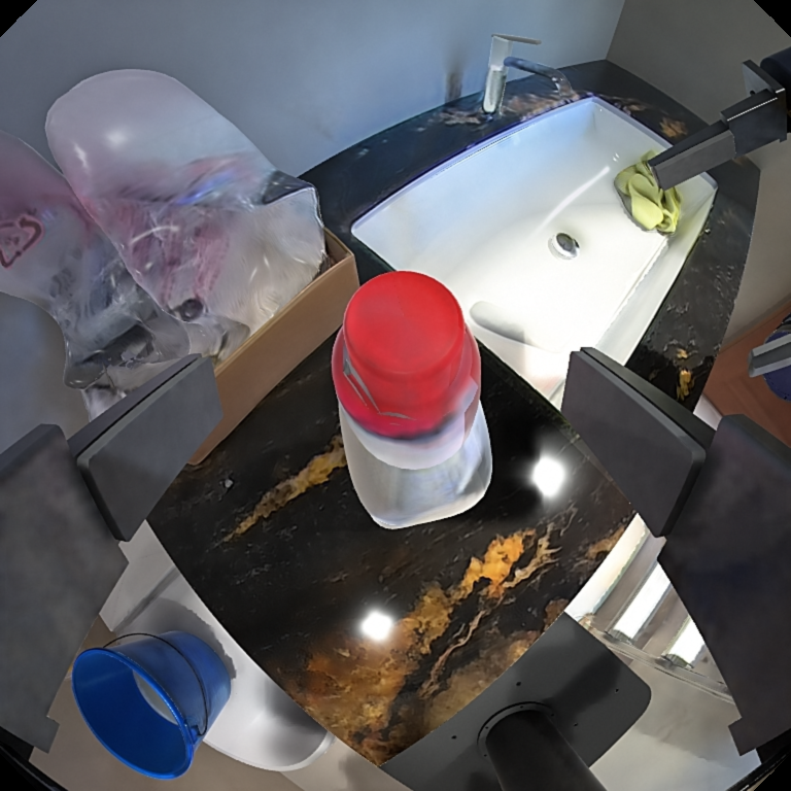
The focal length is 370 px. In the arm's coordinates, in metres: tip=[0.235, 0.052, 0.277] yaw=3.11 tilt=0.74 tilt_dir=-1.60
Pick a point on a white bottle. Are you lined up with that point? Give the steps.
White bottle: pixel (377, 480)
Going straight down, the gripper lands at: (397, 475)
Error right in the image ≈ -0.005 m
Error up in the image ≈ -0.021 m
Image right, in the arm's axes = (cos(yaw), sin(yaw)) = (cos(3.11), sin(3.11)) = (-1.000, 0.032)
Image up, in the arm's axes = (-sin(yaw), cos(yaw)) = (-0.032, -1.000)
Move = error right * image right + error up * image up = -0.005 * (-1.000, 0.032) + (-0.021) * (-0.032, -1.000) = (0.006, 0.021) m
Goal = tip + move = (0.235, 0.052) + (0.006, 0.021) = (0.241, 0.073) m
Length of the move = sqrt(0.006^2 + 0.021^2) = 0.022 m
Lined up (within 0.02 m)? 0.022 >= 0.02, so no
